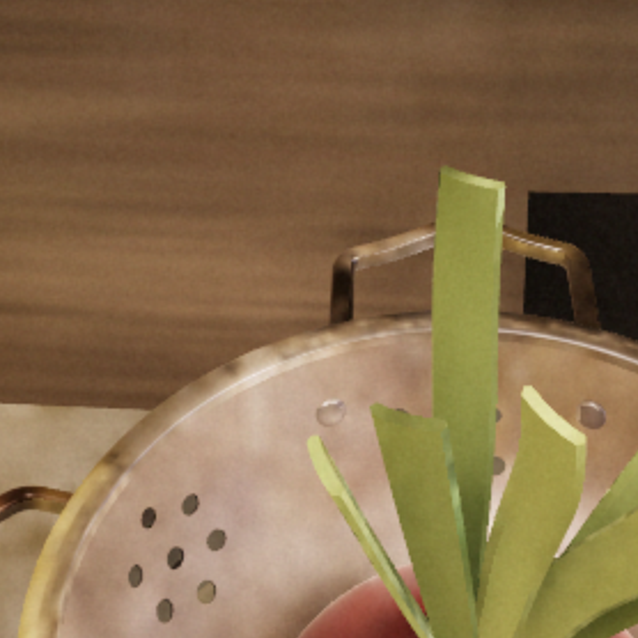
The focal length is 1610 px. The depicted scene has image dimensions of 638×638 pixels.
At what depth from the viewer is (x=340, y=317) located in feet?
0.707

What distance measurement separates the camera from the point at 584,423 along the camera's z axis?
21.1cm

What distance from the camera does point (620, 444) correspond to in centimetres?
20.9

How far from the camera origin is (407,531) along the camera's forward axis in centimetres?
14.7

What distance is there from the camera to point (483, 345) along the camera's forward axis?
0.150 metres

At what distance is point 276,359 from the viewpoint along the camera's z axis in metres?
0.207

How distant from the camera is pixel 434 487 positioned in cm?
13.6

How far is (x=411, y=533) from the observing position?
147 millimetres

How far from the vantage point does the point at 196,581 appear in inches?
8.04

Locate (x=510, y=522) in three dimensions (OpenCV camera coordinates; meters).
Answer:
(0.017, 0.018, 0.143)

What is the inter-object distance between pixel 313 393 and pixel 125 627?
39 millimetres

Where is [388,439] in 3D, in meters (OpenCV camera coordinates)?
(0.006, 0.010, 0.131)

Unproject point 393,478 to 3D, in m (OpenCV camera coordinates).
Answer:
(0.006, 0.014, 0.138)
